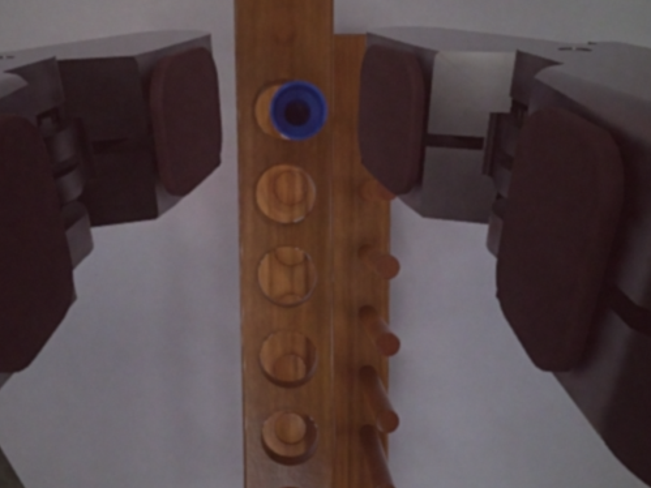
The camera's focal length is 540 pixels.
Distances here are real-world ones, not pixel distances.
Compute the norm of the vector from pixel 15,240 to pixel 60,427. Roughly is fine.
Roughly 0.26 m.
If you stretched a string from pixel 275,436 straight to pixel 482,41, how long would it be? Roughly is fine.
Roughly 0.22 m.
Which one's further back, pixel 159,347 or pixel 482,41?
Pixel 159,347.
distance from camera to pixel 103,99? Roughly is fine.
Roughly 0.10 m.
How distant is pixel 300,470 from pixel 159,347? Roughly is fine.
Roughly 0.11 m.
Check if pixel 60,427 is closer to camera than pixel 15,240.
No.
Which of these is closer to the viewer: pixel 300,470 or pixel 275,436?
Pixel 300,470.
